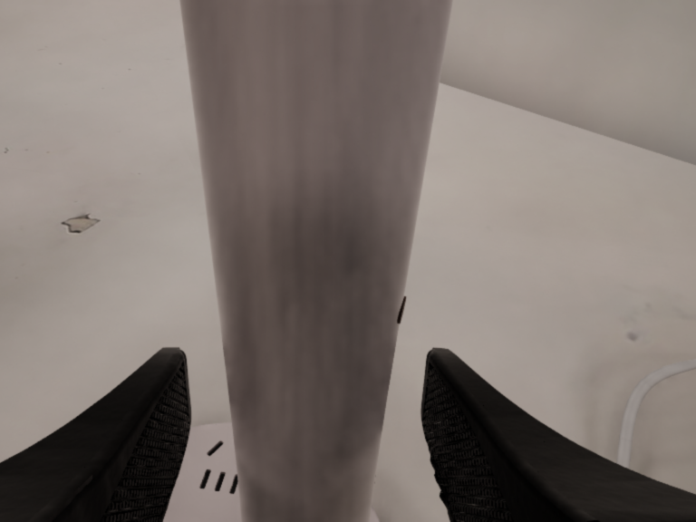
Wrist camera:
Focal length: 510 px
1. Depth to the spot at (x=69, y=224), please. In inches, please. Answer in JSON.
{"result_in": 15.4}
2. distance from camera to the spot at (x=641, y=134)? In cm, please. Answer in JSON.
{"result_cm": 56.4}
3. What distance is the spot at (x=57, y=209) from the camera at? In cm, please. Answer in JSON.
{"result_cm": 40.4}
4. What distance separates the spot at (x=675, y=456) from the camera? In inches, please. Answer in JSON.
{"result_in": 10.7}
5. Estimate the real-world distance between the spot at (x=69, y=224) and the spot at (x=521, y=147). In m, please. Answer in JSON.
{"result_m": 0.431}
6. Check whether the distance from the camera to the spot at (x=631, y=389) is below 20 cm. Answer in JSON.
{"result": false}
